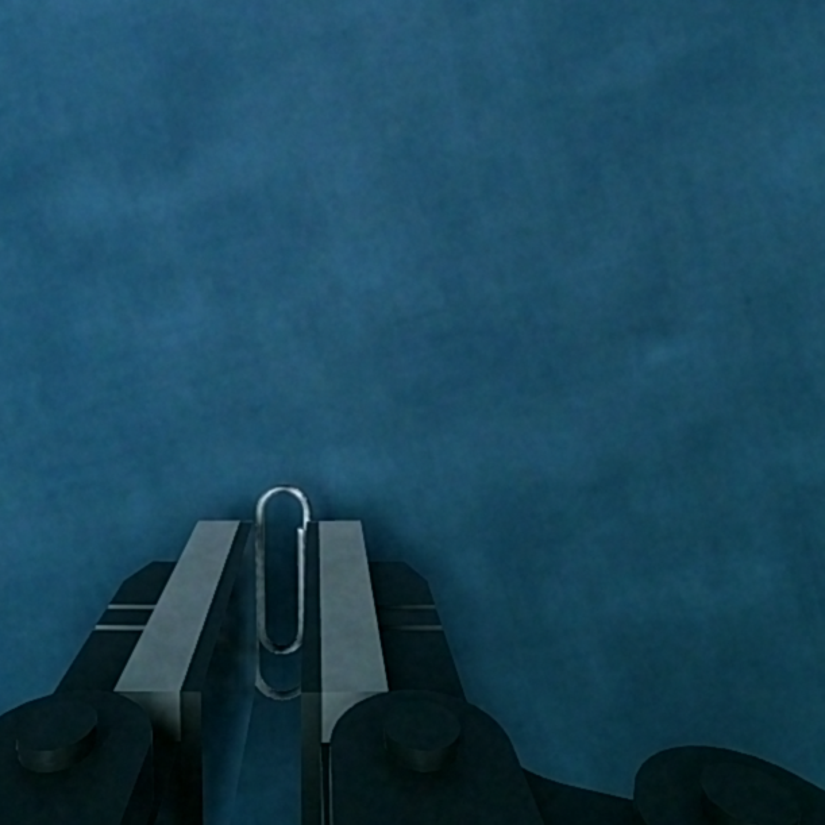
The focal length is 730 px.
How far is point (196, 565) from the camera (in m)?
0.077
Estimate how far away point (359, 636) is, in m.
0.063
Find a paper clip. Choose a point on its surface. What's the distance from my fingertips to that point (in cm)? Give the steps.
Where the fingertips would meet: pixel (278, 623), depth ≈ 8.6 cm
Paper clip: pixel (259, 627), depth ≈ 9.3 cm
Forward = object depth - fingertip depth = 9.3 - 8.6 = 0.7 cm
Right of the fingertips ≈ -0.3 cm
Down from the fingertips ≈ 0.3 cm
Straight-line distance = √(forward² + right² + down²) = √(0.7² + (-0.3)² + 0.3²) = 0.8 cm
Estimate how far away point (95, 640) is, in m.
0.070
